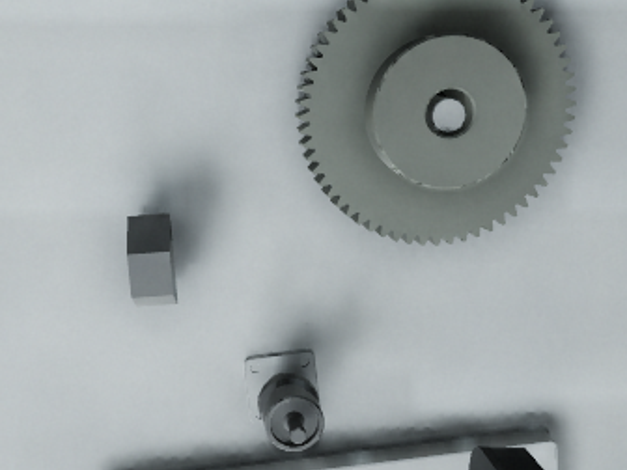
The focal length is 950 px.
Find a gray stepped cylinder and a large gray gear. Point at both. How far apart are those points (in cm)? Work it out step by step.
Gray stepped cylinder: at (277, 398), depth ≈ 21.7 cm
Large gray gear: at (430, 21), depth ≈ 21.2 cm
Gap across the image ≈ 9.1 cm
Depth gap = 21.7 - 21.2 = 0.5 cm
Straight-line distance = sqrt(gap across the image^2 + depth gap^2) = sqrt(9.1^2 + 0.5^2) = 9.1 cm
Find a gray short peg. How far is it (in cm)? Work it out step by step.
Location: (150, 273)
Edge pixels: (146, 214), (154, 305)
Span in the image = sqrt((154 - 146)^2 + (305 - 214)^2) = 91 px
Physical span ≈ 2.1 cm
Depth = focal length * physical span / span in the image = 950 * 2.1 / 91 = 21.9 cm
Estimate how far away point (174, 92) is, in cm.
22.5
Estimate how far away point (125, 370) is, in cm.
24.1
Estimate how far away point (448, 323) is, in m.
0.238
